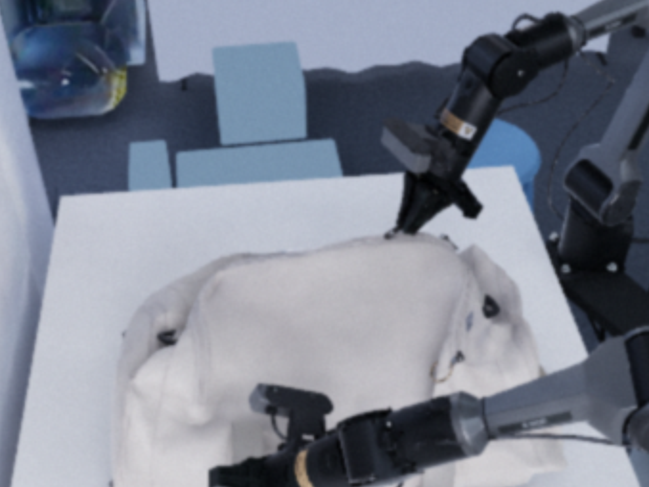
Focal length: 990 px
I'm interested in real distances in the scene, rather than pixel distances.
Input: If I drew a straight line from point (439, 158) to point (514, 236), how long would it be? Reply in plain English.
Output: I get 0.39 m.
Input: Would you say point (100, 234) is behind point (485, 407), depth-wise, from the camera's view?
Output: yes
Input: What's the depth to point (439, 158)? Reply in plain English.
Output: 1.16 m.
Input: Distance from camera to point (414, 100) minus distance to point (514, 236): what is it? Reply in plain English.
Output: 1.65 m more distance.
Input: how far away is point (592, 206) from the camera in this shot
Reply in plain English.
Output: The camera is 1.36 m from point (592, 206).
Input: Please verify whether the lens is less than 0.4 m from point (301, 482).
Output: no
